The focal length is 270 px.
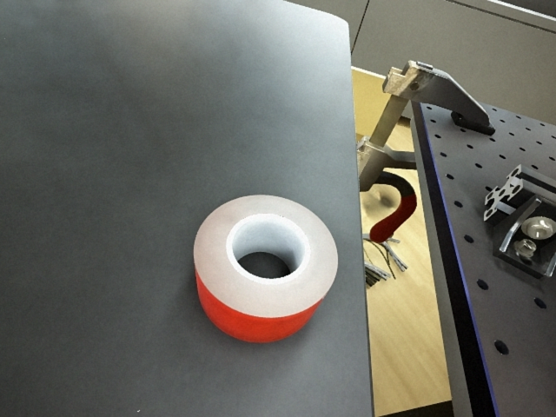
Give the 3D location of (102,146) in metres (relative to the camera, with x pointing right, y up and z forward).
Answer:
(-0.097, 0.035, 0.154)

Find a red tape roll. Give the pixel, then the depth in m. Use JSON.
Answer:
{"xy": [228, 239], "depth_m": 0.095}

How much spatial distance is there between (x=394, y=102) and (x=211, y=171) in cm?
20.7

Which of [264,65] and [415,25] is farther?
[415,25]

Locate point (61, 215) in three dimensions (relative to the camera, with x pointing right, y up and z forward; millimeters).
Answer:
(-93, -3, 120)

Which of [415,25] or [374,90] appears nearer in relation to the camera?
[374,90]

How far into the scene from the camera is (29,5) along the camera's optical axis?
0.272 m

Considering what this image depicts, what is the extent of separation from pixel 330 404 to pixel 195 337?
0.167 feet

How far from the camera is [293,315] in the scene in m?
0.081

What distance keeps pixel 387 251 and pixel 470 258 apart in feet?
3.298

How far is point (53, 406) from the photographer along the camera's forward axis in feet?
0.257

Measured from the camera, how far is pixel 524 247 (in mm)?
138

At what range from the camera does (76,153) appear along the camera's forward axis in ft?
0.483

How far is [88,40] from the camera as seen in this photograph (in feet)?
0.797

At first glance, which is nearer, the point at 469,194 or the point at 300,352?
the point at 300,352

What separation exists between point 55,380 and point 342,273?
0.346ft

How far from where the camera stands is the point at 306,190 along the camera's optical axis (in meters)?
0.157

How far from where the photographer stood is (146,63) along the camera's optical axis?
0.232m
